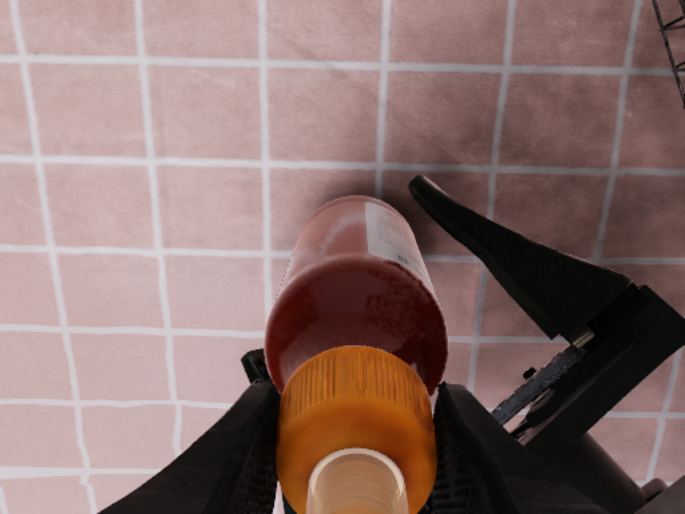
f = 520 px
**Is point x=634, y=43 nearer to the camera than point x=668, y=337, or the other way round?**
point x=668, y=337

**What is the direct line distance between point x=102, y=372 and the black wire container near x=669, y=28, in inches? Number only.**
10.3

**Need depth of the black wire container near x=669, y=28 from the camera. Measure in inches. Number only.**
6.1

